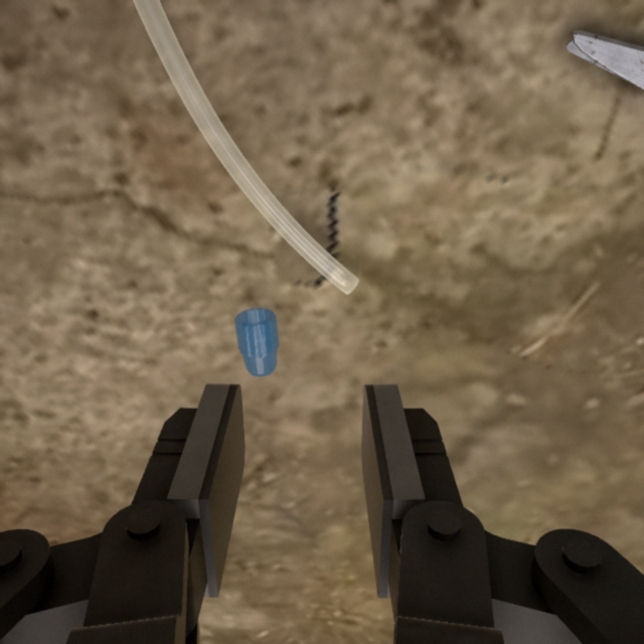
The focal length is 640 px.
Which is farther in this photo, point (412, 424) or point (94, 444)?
point (94, 444)

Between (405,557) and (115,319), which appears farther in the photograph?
(115,319)

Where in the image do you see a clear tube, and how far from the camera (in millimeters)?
(274,210), 162 millimeters

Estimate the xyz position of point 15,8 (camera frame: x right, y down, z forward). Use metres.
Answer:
(-0.069, -0.071, 0.146)

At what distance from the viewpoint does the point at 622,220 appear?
170 millimetres

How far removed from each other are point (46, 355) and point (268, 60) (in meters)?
0.104

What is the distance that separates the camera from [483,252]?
173 mm

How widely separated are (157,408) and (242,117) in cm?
9.0

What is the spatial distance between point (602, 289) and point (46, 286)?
153 millimetres

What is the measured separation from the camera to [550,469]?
0.207m

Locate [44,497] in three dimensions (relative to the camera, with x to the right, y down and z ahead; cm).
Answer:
(-9.1, 5.7, 21.1)

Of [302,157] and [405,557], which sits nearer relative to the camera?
[405,557]

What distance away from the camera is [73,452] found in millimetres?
203

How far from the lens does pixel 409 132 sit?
159mm

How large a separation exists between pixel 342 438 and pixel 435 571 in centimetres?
11.4

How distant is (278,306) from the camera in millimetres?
180

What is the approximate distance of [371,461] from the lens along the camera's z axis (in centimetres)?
12.0

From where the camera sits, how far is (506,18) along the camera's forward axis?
14.8 centimetres
